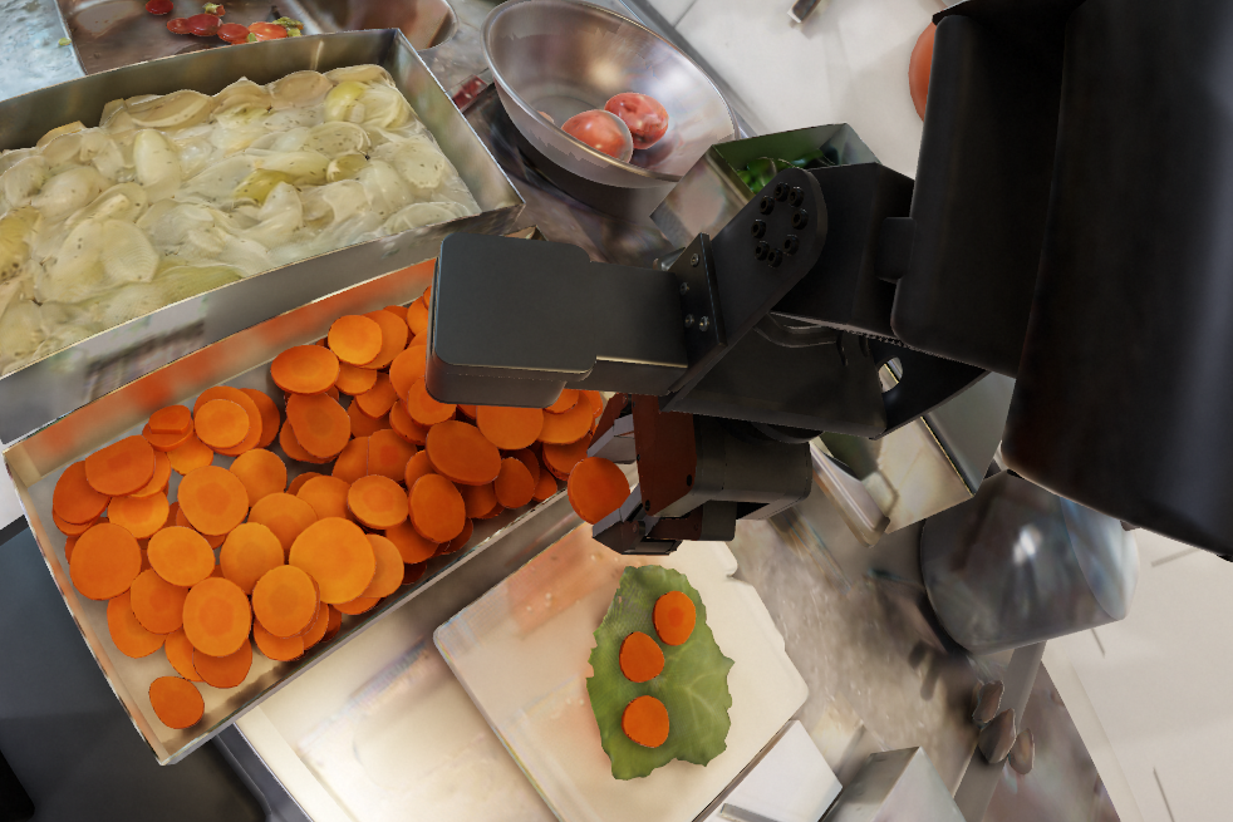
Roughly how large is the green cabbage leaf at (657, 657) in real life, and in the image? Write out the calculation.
Actual size ≈ 12.4 cm
Edges: (641, 566), (676, 757)
Size in pixels = √((676 - 641)² + (757 - 566)²) = 194 px
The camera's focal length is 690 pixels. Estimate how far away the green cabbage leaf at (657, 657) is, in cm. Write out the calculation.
Depth = focal length × actual size / size in pixels = 690 × 12.4 / 194 = 44.1 cm
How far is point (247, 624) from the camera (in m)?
0.29
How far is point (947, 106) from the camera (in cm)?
13.2
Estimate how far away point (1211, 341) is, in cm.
8.6
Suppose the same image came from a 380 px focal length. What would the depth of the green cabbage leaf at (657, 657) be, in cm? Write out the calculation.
Depth = focal length × actual size / size in pixels = 380 × 12.4 / 194 = 24.3 cm
